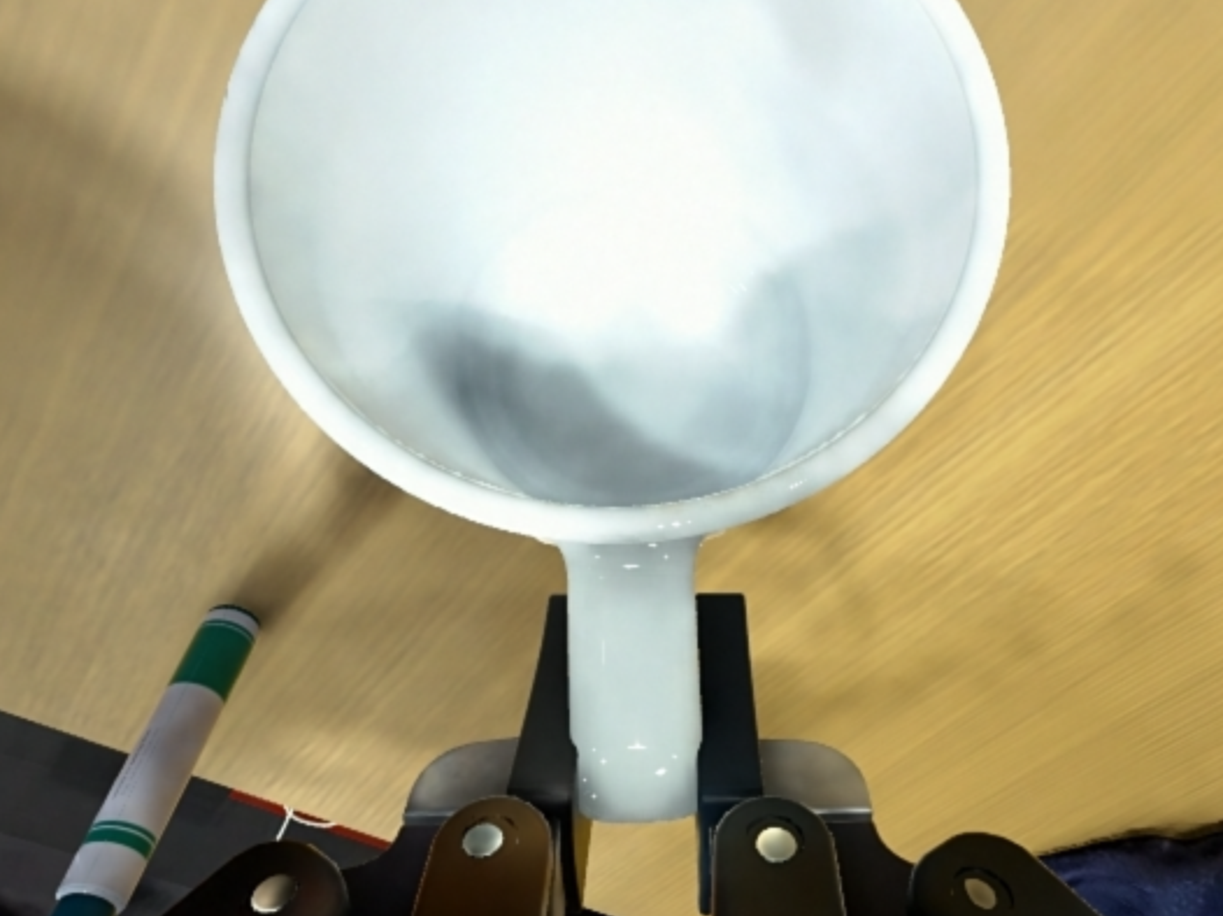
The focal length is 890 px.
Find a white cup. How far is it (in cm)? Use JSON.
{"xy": [482, 112], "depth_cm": 15.1}
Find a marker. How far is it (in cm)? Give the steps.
Pixel: (191, 689)
Edge pixels: (93, 894), (244, 609)
Size in the image = sqrt((244 - 93)**2 + (894 - 609)**2) = 323 px
True size ~ 9.3 cm
Distance = focal length * true size / size in the image = 890 * 9.3 / 323 = 25.6 cm
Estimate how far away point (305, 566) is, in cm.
28.9
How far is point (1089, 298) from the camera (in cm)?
23.1
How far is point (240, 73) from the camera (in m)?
0.107
